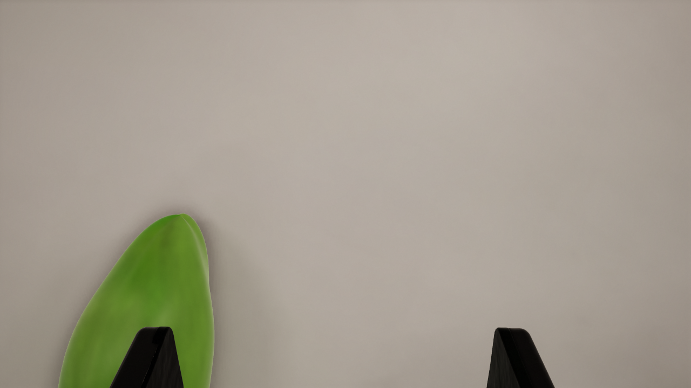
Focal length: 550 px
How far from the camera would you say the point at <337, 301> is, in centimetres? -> 22.7cm
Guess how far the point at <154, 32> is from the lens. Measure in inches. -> 8.8in
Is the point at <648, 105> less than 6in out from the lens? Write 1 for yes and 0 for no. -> 0
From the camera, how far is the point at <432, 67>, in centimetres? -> 23.4cm
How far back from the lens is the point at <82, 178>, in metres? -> 0.220m
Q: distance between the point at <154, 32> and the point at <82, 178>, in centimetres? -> 6.6cm
